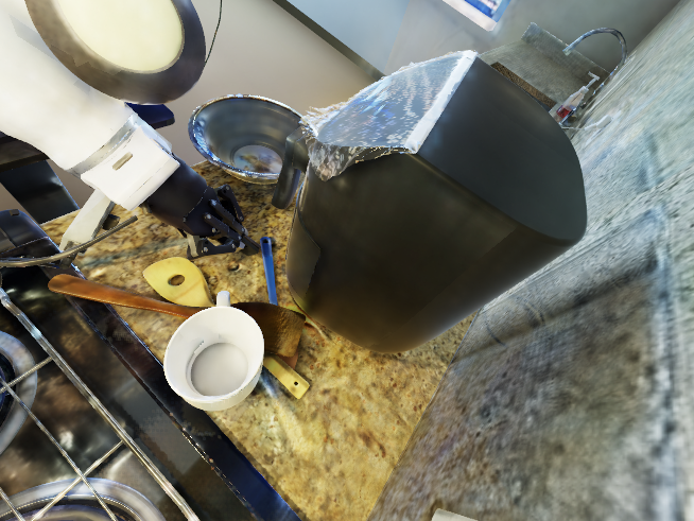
Judging by depth only, is the wooden spatula near (88, 288) nearer to the viewer than the film near (378, 129)? Yes or no? -> no
Tell me: the wire rack near (68, 370) or the blue utensil near (270, 279), which is nearer the camera? Answer in a sentence. -> In this photo, of the wire rack near (68, 370) and the blue utensil near (270, 279), the one closer to the camera is the wire rack.
Which lies at a shorter distance from the camera: the white cup near (212, 357) or the spot at pixel (596, 431)? Answer in a sentence. -> For the white cup near (212, 357) versus the spot at pixel (596, 431), closer to the camera is the spot at pixel (596, 431).
At what distance from the camera does the spot at pixel (552, 302) appear? Answer in a sentence. -> The camera is separated from the spot at pixel (552, 302) by 358 mm.
What's the z-distance of the spot at pixel (131, 231) from the camera? Answer in a sentence. -> In this image, the depth of the spot at pixel (131, 231) is roughly 494 mm.
What's the camera's distance to the spot at pixel (29, 308)? Answer in a sentence. -> Along the camera's viewing axis, the spot at pixel (29, 308) is 399 mm out.
Distance of the spot at pixel (262, 514) from camera < 200 mm? Yes or no? -> no
